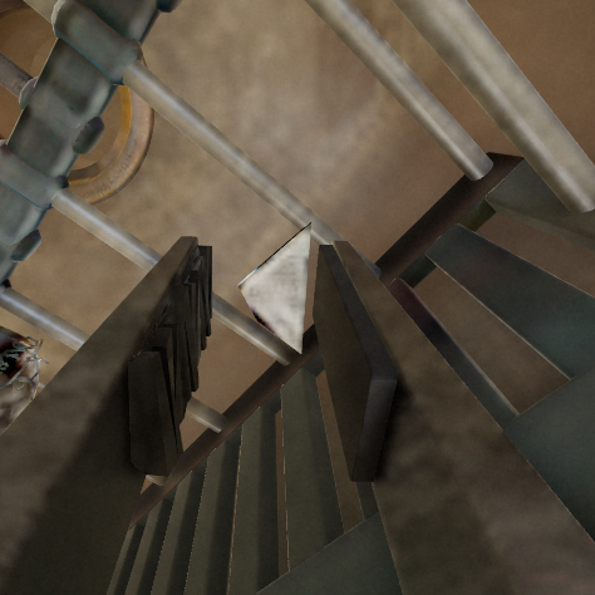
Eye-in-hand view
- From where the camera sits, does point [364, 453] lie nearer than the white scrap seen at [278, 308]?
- Yes
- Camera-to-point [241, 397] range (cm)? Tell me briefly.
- Point [241, 397] lies at roughly 12.5 cm from the camera.
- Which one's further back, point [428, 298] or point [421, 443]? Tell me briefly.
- Of the pair point [428, 298] and point [421, 443], the one farther out is point [428, 298].
